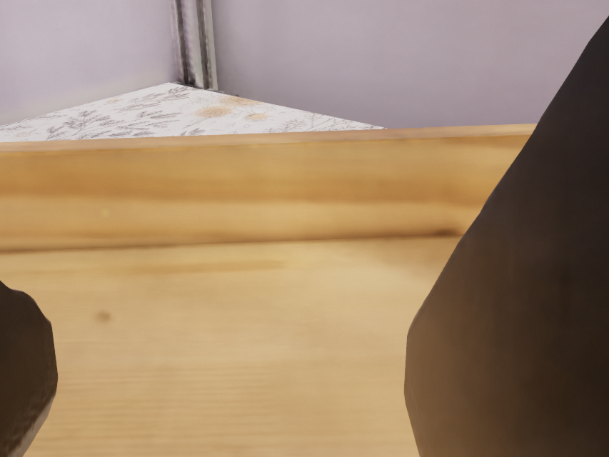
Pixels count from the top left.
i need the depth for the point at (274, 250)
~28.5cm
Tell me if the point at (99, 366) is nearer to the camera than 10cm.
no
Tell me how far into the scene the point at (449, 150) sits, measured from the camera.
~27.5cm
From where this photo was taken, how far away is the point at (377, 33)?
~52.9cm
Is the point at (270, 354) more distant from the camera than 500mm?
no
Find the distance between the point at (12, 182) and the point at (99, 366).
~10.5cm
